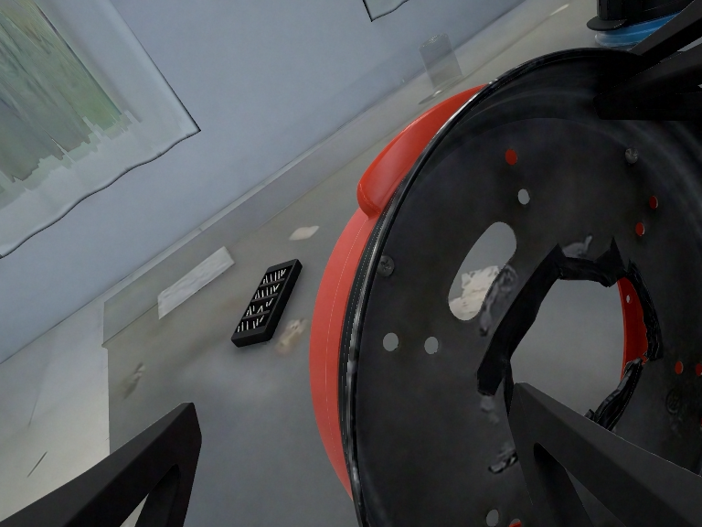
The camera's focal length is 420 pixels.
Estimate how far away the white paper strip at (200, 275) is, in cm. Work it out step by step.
Actual size ~ 15.8 cm
Edge pixels: (158, 307), (230, 254)
Size in the image = sqrt((230 - 158)**2 + (307 - 254)**2) = 89 px
Depth = focal length * actual size / size in the image = 420 * 15.8 / 89 = 74.6 cm
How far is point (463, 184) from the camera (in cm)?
16.4
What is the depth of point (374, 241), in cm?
12.7
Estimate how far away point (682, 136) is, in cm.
19.5
